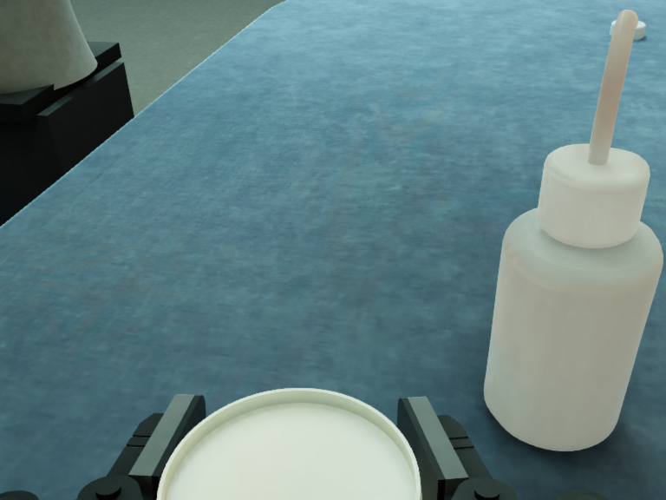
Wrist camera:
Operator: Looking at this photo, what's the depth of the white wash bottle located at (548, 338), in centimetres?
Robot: 23.2 cm, roughly.
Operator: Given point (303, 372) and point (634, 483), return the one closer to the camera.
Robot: Point (634, 483), by the look of it.
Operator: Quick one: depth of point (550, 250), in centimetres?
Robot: It's roughly 22.7 cm from the lens.
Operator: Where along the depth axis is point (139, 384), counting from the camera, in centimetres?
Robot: About 29.7 cm from the camera.
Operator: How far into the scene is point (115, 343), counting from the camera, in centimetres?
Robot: Maybe 32.1 cm.
